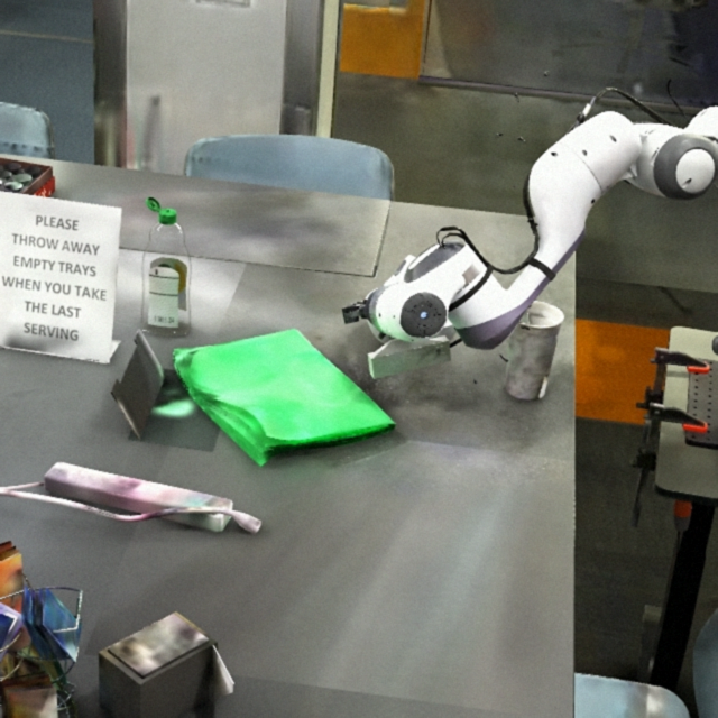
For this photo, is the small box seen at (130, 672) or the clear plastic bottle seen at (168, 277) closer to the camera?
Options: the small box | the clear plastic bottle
the small box
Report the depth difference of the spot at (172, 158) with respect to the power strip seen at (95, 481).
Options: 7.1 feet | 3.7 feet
7.1 feet
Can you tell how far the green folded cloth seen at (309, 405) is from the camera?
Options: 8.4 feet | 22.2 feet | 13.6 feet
8.4 feet
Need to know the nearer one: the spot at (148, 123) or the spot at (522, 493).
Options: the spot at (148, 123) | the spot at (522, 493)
the spot at (522, 493)
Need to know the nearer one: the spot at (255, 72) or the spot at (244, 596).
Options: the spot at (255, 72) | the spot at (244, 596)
the spot at (244, 596)
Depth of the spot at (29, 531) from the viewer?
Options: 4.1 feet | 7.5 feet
7.5 feet
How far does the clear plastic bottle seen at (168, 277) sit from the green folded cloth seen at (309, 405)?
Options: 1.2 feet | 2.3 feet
1.2 feet
